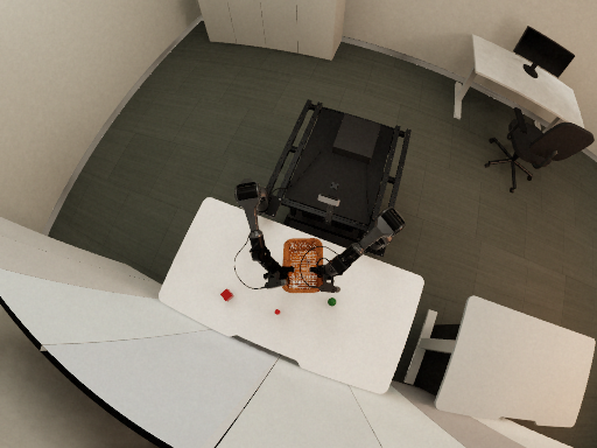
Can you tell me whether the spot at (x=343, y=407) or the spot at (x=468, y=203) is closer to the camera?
spot at (x=343, y=407)
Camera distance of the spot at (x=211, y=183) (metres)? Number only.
2.50
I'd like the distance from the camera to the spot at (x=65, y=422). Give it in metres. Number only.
0.73
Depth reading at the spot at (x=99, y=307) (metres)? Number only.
0.81
